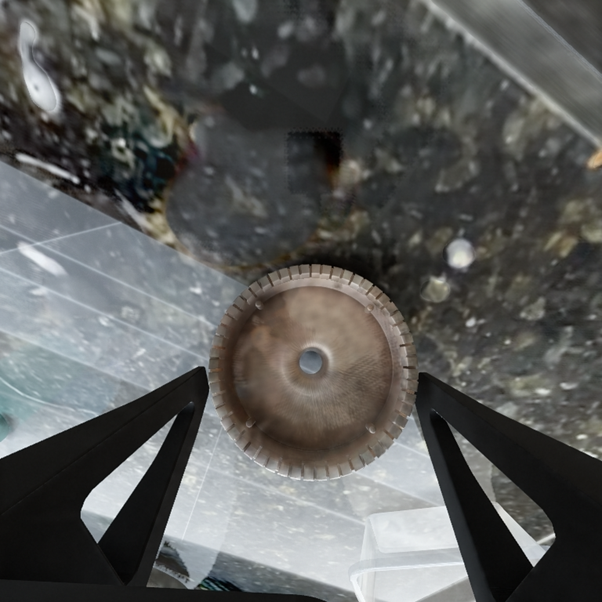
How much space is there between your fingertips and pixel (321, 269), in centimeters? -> 4.8cm
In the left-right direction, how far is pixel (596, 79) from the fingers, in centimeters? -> Right by 8.0cm
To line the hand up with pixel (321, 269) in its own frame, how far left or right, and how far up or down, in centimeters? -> Right by 0.4cm; up by 4.5cm
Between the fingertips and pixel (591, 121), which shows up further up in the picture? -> Pixel (591, 121)
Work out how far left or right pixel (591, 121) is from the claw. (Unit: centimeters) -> Right by 9.5cm
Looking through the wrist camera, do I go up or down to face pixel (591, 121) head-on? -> Up
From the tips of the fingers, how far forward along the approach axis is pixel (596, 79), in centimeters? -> 1.0cm
